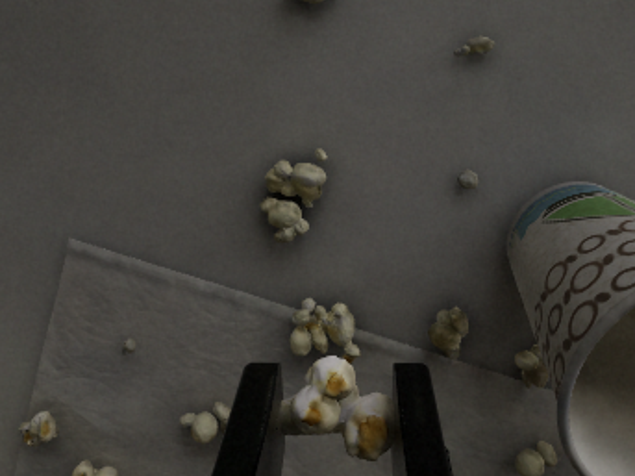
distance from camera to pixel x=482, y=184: 25.2 cm
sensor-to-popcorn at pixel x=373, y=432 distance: 10.3 cm
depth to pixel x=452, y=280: 27.3 cm
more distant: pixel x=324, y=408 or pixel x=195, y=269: pixel x=195, y=269
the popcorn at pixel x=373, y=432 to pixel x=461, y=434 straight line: 22.7 cm
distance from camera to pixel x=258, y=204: 26.2 cm
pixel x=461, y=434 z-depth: 30.7 cm
